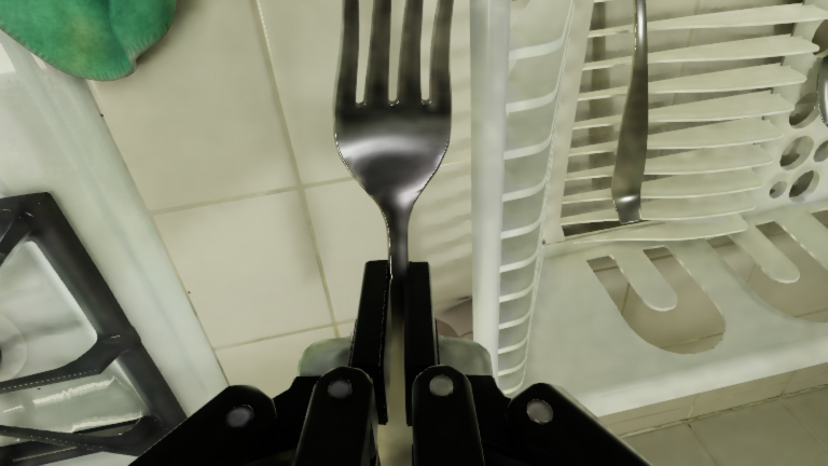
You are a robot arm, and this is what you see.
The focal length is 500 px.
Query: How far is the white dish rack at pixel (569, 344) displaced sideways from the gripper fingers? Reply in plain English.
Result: 89 mm to the right to line up with the white dish rack at pixel (569, 344).
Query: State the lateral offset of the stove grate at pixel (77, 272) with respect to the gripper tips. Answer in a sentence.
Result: That's 186 mm to the left.
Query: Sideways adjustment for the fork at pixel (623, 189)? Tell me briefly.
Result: About 127 mm to the right, I think.
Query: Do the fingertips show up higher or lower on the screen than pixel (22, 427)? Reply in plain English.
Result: In the photo, the fingertips appear higher than pixel (22, 427).
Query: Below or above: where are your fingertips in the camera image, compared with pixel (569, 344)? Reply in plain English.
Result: The fingertips appear above pixel (569, 344) in the camera image.
